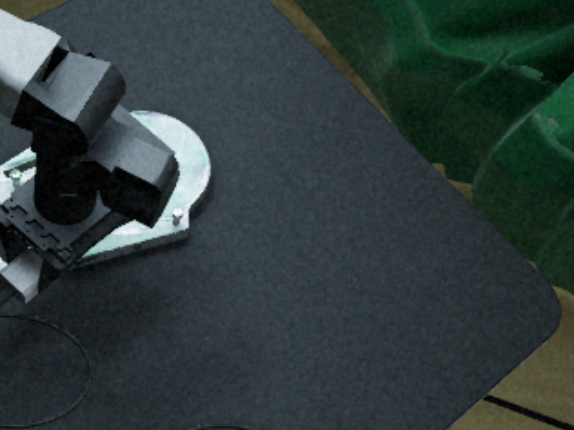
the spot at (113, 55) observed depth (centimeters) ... 132.7
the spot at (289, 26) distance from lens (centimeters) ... 140.7
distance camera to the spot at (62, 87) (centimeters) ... 86.6
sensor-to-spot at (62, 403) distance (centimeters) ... 108.7
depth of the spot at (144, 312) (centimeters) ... 115.7
